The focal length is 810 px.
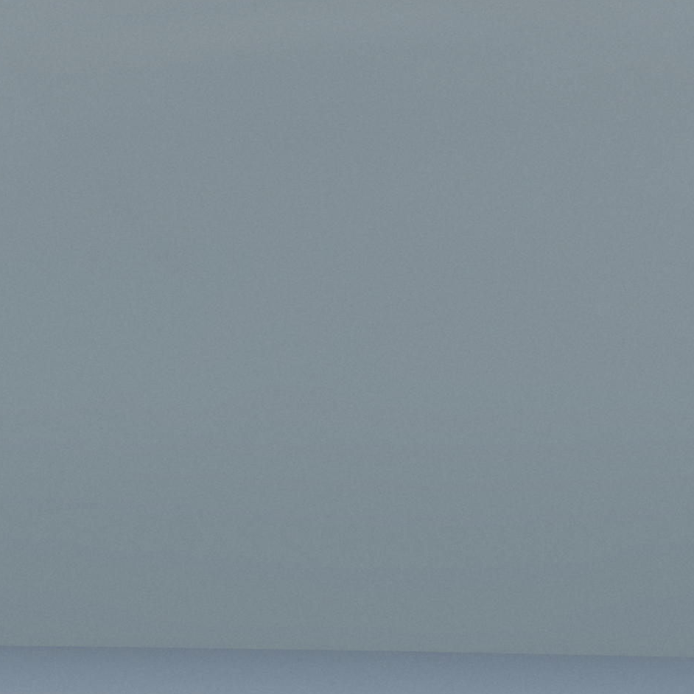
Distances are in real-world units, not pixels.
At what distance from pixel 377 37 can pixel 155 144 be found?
0.039 meters

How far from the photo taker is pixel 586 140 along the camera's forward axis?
0.061 metres

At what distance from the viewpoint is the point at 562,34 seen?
89 mm

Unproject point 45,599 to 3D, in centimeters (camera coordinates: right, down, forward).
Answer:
(-1.0, 0.8, 2.6)

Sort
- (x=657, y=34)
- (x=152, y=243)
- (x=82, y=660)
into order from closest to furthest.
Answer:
(x=82, y=660)
(x=152, y=243)
(x=657, y=34)

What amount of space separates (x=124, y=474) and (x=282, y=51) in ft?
0.227

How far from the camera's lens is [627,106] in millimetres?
67

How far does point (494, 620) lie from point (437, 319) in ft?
0.058

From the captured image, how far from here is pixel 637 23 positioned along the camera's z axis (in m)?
0.092

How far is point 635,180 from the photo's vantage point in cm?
5.4

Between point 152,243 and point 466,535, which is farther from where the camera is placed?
point 152,243

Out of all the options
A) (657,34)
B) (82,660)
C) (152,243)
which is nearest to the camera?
(82,660)

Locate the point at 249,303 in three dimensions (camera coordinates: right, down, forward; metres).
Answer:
(-0.005, -0.002, 0.041)

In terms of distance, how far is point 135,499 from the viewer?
2.9 cm

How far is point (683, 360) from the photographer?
0.036 metres

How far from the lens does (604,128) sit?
63 mm

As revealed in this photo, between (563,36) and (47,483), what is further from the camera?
(563,36)

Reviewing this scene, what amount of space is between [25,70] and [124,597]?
0.258 ft

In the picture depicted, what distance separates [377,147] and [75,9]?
84 mm

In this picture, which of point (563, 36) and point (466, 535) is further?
point (563, 36)

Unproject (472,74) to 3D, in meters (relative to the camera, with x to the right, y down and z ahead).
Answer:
(0.012, -0.026, 0.077)

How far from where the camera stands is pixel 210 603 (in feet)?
0.083
